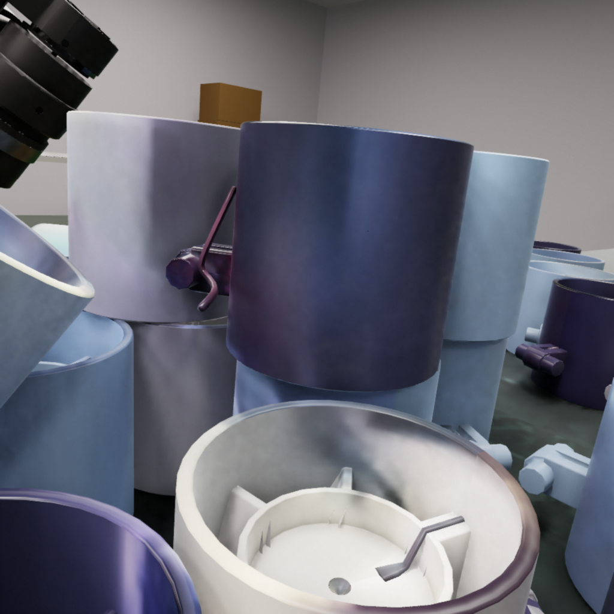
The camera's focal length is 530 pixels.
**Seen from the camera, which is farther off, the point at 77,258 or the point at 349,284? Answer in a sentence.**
When the point at 77,258 and the point at 349,284 are compared by camera distance, the farther is the point at 77,258.

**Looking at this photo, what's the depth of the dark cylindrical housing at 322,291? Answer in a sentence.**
The dark cylindrical housing at 322,291 sits 11.0 centimeters from the camera.

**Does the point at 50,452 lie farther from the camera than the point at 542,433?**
No.

